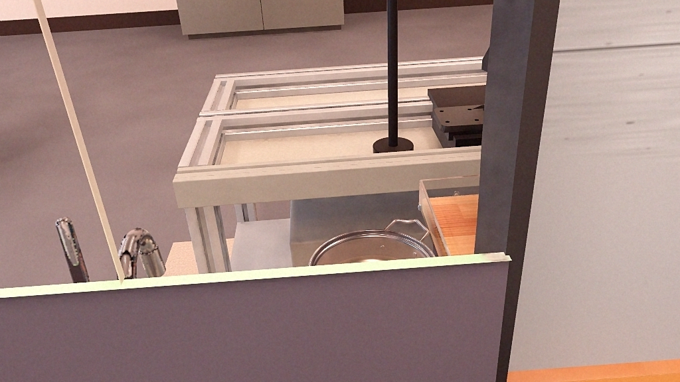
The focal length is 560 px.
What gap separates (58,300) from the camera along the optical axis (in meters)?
0.327

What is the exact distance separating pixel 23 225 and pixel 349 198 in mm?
1120

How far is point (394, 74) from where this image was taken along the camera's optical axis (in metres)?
0.762

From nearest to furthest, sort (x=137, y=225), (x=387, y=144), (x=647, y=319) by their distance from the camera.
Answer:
(x=647, y=319) < (x=387, y=144) < (x=137, y=225)

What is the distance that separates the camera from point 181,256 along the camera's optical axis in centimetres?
142.6

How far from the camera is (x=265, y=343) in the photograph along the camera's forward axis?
352 millimetres

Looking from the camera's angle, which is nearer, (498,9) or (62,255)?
(498,9)

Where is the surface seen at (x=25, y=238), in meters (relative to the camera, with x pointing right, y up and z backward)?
(-0.865, -0.131, -1.538)

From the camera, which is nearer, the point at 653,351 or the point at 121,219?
the point at 653,351

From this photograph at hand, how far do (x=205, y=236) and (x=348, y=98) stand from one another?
1.309 feet

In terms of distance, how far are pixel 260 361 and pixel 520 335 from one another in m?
0.174

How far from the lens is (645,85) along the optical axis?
0.293 meters

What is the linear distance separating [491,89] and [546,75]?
0.186 feet

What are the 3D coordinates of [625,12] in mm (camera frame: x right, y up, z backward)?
(140, 88, -274)

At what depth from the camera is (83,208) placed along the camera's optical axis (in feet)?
5.466

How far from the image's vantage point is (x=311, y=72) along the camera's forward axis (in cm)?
105.2

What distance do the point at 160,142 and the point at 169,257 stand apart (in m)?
0.762

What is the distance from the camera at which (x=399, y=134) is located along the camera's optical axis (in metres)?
0.881

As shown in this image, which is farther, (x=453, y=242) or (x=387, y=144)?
(x=387, y=144)

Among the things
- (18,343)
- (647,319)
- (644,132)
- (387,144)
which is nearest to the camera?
(644,132)

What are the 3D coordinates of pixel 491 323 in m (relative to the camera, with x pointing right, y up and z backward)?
(0.096, -0.084, -0.354)

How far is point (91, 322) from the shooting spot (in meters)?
0.337

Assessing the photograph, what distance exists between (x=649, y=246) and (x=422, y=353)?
0.156 m
